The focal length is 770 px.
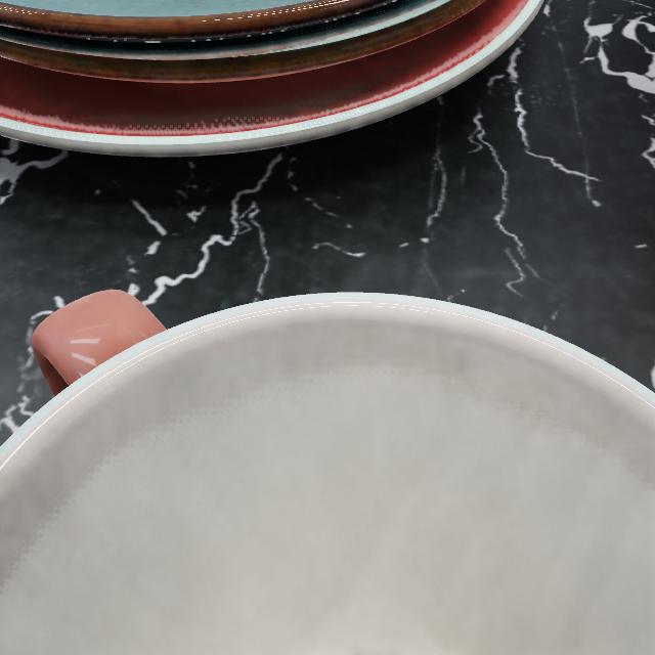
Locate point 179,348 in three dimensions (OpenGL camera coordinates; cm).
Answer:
(-1.3, -0.2, -6.9)

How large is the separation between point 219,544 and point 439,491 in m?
0.028

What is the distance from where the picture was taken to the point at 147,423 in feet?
0.239

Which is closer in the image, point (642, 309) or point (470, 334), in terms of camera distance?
point (470, 334)

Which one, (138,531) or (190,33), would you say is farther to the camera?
(190,33)

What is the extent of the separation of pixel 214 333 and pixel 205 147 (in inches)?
4.74

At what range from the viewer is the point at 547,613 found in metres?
0.094

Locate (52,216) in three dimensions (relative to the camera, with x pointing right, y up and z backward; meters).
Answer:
(-0.073, 0.030, -0.207)

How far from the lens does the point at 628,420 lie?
2.56 inches

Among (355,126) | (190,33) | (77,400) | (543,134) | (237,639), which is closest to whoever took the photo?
(77,400)

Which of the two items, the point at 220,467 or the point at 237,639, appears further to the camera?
the point at 237,639

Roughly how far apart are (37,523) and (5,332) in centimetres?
12.8

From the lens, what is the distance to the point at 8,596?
6.5 centimetres

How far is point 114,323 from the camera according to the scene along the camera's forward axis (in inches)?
3.57

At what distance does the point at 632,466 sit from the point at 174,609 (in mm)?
58

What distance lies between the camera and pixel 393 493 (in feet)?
0.316

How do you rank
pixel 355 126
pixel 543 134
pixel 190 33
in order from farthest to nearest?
pixel 543 134 → pixel 355 126 → pixel 190 33

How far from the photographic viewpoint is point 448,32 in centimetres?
22.6

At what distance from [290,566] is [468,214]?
123mm

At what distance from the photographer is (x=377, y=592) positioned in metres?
0.114

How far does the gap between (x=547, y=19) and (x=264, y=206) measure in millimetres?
126

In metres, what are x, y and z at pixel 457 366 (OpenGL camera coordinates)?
(0.012, -0.004, -0.074)

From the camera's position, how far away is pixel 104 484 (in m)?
0.073
